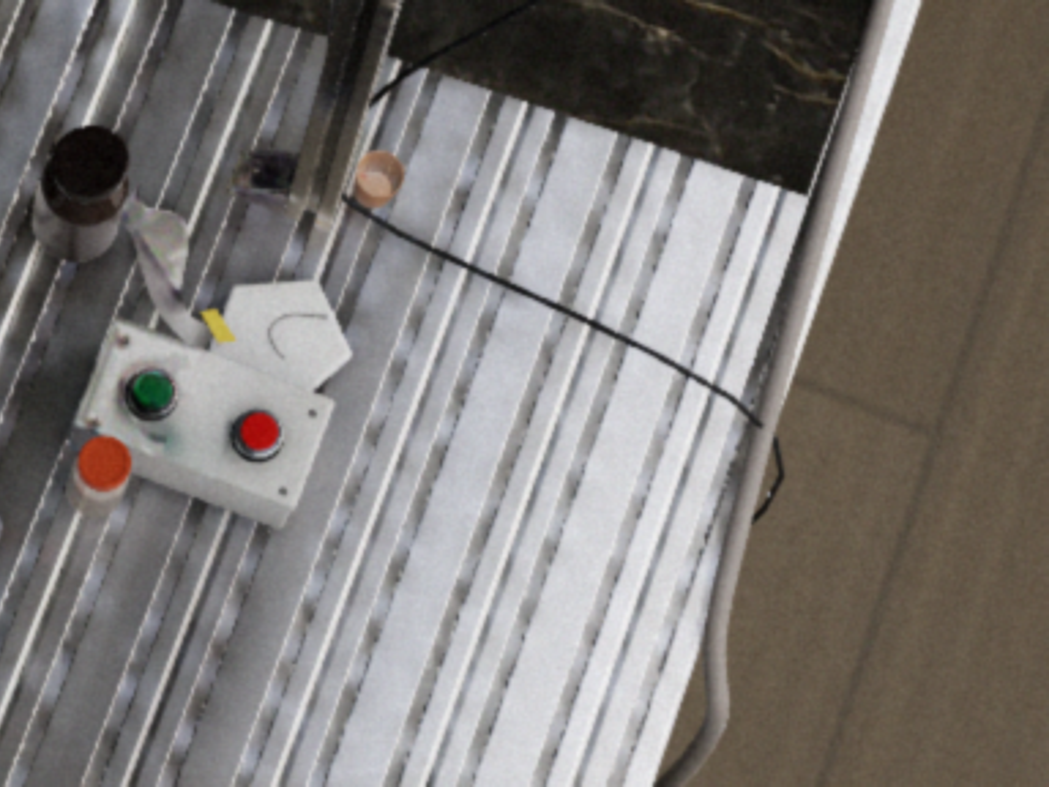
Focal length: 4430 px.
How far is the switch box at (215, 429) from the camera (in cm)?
253.4
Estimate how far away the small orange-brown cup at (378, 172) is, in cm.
269.0
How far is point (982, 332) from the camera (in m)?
3.477
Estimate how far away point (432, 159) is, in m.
2.657
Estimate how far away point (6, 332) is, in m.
2.602
